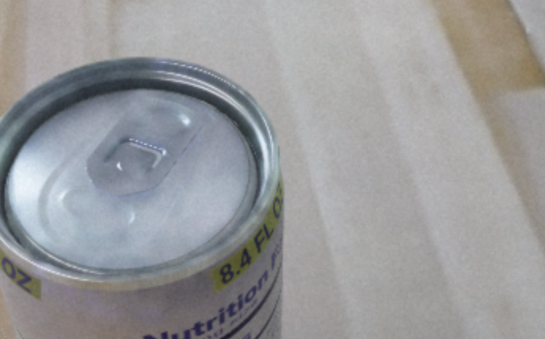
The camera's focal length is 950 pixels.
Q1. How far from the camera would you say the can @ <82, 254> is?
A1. 152 mm

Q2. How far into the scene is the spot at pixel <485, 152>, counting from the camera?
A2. 344 mm

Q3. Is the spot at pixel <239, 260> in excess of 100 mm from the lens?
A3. yes

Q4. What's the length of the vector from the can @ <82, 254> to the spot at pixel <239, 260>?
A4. 25 mm

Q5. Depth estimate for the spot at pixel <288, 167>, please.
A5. 339 mm

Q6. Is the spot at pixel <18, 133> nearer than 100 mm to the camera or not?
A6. no

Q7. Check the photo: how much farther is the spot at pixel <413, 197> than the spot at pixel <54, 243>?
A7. 177 mm

